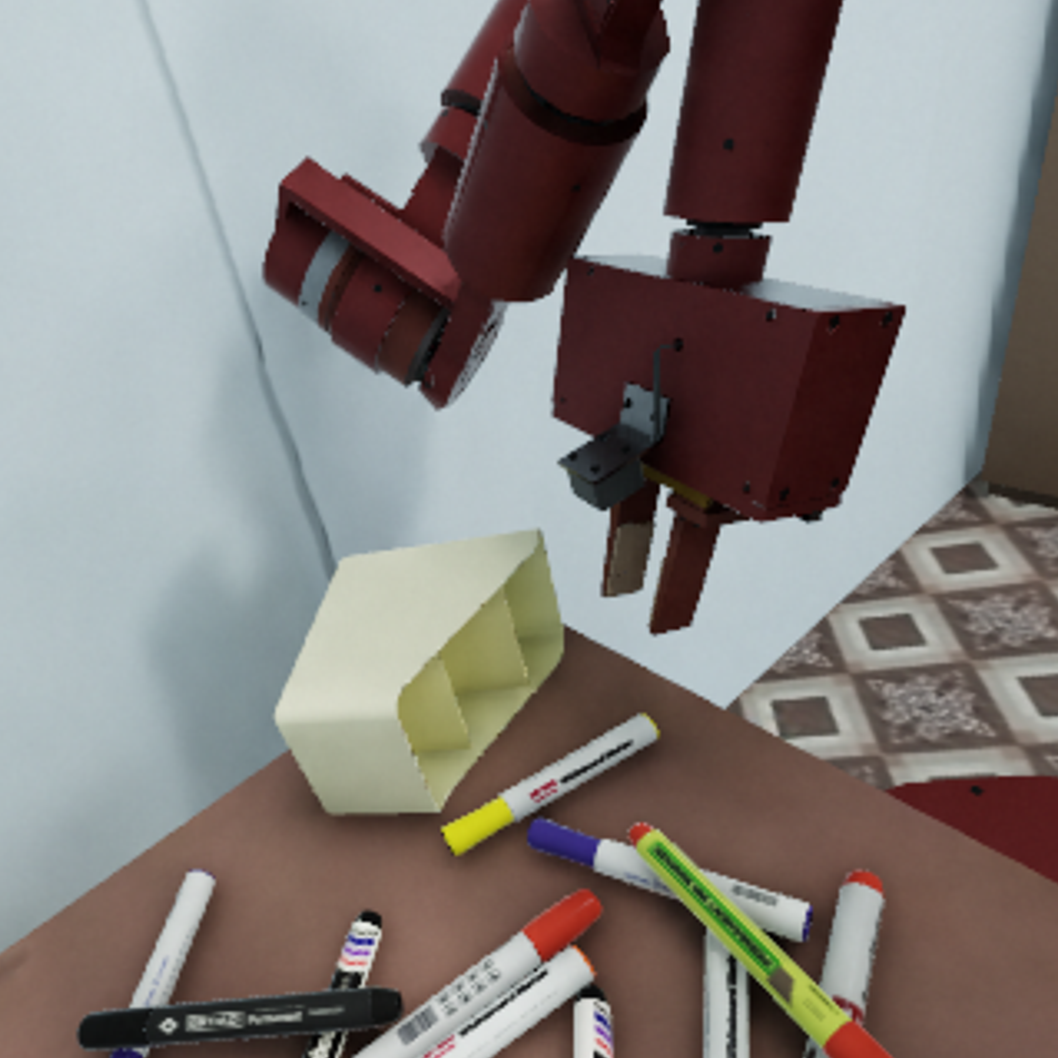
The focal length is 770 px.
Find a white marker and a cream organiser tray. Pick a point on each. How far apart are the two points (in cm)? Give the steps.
White marker: pixel (522, 797), depth ≈ 40.8 cm
Cream organiser tray: pixel (412, 625), depth ≈ 42.5 cm
Difference across the image ≈ 10.8 cm
Depth difference = 42.5 − 40.8 = 1.7 cm
Total distance = √(difference across the image² + depth difference²) = √(10.8² + 1.7²) = 10.9 cm
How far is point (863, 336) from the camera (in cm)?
26.0
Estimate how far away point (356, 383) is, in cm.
72.2
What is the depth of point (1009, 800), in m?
0.909
